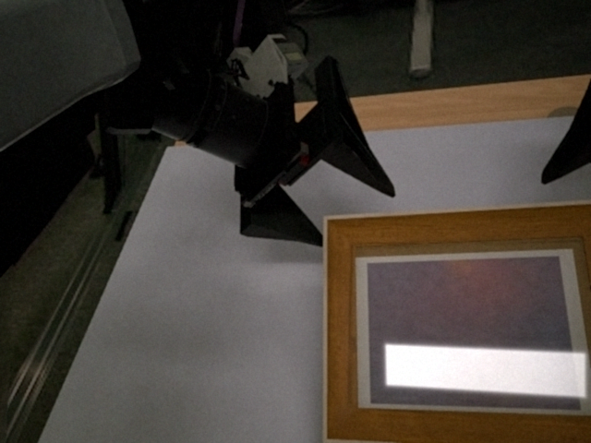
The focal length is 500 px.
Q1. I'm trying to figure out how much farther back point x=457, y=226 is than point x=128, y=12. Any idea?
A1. 169mm

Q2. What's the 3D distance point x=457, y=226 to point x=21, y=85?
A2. 350mm

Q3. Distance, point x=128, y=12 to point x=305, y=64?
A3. 214mm

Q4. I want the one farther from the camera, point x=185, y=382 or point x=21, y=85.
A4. point x=185, y=382

